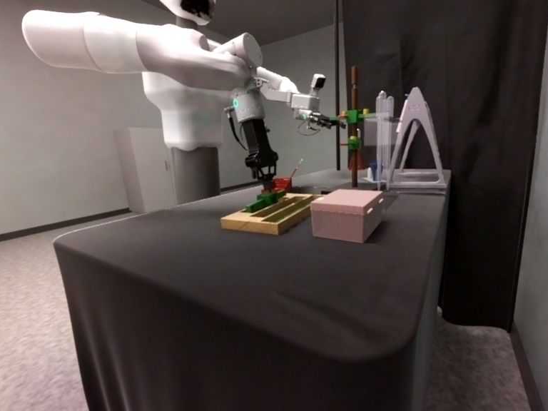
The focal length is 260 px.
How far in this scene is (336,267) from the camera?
0.286 metres

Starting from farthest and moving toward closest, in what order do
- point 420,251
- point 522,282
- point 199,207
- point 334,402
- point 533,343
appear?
point 522,282 → point 533,343 → point 199,207 → point 420,251 → point 334,402

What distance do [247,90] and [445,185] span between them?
560mm

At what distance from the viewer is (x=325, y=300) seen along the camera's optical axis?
0.746 feet

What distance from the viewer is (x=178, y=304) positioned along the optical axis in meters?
0.274

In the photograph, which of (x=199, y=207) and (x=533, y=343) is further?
(x=533, y=343)

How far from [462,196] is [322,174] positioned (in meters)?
0.610

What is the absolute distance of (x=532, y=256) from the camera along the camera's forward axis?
0.830 meters

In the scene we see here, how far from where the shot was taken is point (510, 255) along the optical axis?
3.163ft

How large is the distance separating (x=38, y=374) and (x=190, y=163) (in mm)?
1105

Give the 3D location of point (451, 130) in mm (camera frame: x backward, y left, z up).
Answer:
(-1028, -784, 333)

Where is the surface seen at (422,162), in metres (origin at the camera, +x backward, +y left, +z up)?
(-1.143, -0.717, 0.209)

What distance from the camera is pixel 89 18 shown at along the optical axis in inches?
18.99

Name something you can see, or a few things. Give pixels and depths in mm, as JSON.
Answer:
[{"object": "green block", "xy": [356, 118], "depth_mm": 635}, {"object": "pink box", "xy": [337, 212], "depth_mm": 356}]

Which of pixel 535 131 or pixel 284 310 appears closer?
pixel 284 310

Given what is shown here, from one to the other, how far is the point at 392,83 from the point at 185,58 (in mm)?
1013

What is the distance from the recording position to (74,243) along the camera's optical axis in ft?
1.499

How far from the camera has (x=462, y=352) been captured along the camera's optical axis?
97.6 centimetres
